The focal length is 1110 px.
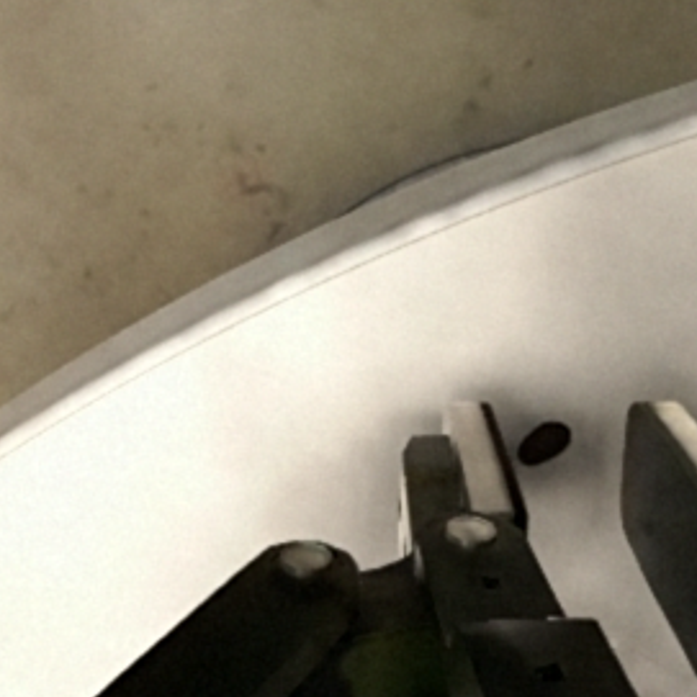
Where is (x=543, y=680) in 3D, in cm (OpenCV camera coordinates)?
(1.6, 2.7, 9.5)

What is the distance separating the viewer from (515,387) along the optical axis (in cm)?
17.5

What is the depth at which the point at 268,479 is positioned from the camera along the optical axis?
18.0 centimetres

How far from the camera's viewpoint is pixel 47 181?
90.3cm

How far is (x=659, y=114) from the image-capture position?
16.9cm

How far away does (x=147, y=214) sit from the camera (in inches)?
36.00

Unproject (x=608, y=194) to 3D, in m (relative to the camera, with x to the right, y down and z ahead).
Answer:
(0.038, -0.023, 0.164)

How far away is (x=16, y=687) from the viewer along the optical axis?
19.3 centimetres

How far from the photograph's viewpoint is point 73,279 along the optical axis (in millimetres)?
933

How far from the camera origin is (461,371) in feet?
0.57

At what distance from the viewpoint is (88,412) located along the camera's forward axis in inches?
6.91

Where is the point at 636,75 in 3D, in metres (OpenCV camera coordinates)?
(0.228, -0.219, 0.883)
